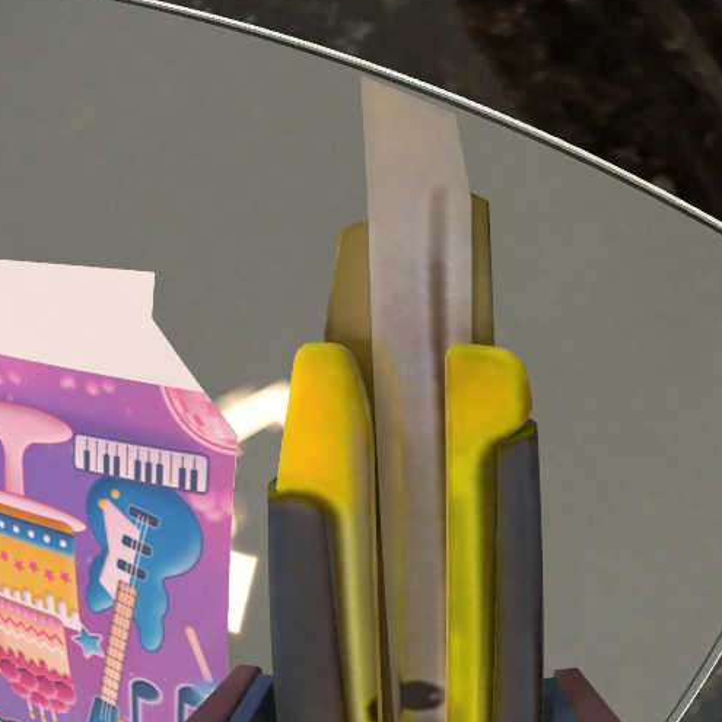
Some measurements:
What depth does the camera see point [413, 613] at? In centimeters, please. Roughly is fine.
7
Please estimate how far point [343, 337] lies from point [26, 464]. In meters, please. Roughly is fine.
0.09
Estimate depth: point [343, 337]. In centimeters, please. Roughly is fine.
7
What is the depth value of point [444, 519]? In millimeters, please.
72
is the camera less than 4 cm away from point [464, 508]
no
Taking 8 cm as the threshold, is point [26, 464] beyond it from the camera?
yes
